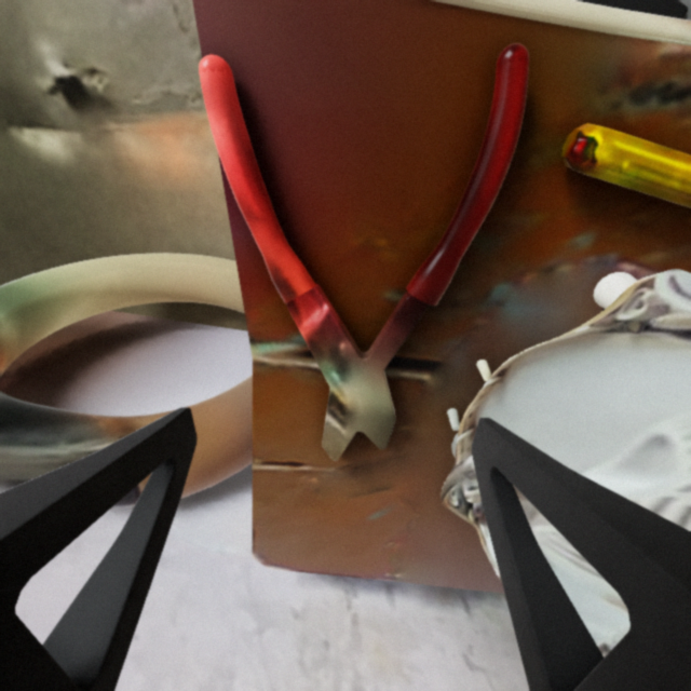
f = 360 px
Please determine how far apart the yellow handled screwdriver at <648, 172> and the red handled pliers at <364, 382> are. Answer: Roughly 16 centimetres.
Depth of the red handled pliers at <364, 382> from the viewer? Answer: It's 21 centimetres away.
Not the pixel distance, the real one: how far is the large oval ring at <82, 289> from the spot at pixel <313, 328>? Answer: Somewhere around 57 centimetres.
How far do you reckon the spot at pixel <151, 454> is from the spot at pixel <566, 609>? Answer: Approximately 11 centimetres.
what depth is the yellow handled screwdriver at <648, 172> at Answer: 16 centimetres from the camera.
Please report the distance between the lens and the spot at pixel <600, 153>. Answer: It's about 15 centimetres away.
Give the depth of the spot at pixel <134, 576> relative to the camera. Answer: Approximately 9 centimetres.
